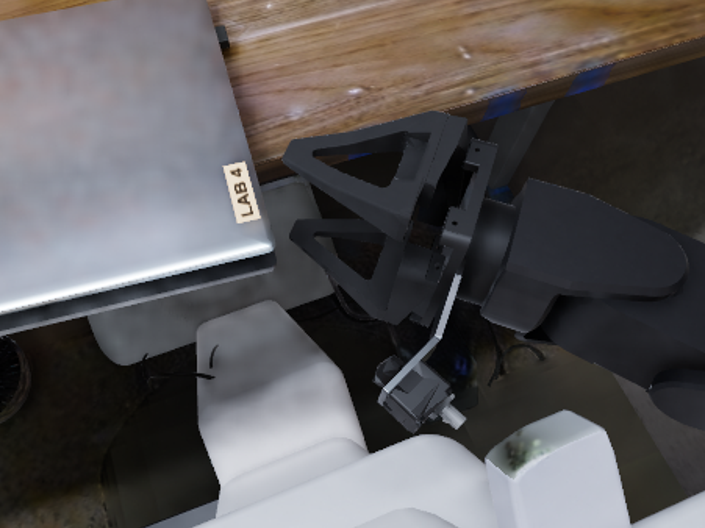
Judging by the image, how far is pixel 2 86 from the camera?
33.2 centimetres

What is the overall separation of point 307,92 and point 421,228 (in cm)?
100.3

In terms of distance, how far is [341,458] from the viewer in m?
0.575

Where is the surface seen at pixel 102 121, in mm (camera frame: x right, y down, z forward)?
(-151, -86, 320)

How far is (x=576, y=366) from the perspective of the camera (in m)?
1.225

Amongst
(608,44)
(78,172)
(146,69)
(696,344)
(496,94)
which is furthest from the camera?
(608,44)

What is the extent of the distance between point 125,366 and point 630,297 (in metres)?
1.098

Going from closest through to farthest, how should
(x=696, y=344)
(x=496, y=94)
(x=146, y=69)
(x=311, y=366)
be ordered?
1. (x=696, y=344)
2. (x=146, y=69)
3. (x=496, y=94)
4. (x=311, y=366)

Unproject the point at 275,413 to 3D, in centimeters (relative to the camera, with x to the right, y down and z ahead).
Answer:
(-9.8, 18.8, 67.1)

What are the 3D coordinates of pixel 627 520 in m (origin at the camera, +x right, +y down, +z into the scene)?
(0.139, 0.131, 0.287)

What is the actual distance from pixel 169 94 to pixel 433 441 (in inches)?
13.36

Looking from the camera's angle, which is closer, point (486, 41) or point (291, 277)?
point (486, 41)

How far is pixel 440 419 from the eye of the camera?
43.79 inches

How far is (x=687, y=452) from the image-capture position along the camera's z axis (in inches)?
42.70

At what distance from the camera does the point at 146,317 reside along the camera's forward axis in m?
1.149

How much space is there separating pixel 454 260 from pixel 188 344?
1.020 meters

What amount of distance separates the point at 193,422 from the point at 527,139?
0.939 metres

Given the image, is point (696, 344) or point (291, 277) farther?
point (291, 277)

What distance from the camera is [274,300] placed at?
1.226 m

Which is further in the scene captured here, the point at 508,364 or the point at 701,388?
the point at 508,364

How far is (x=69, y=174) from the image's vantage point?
298 mm

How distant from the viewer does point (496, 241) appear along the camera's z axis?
0.283 m

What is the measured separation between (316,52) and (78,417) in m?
1.000
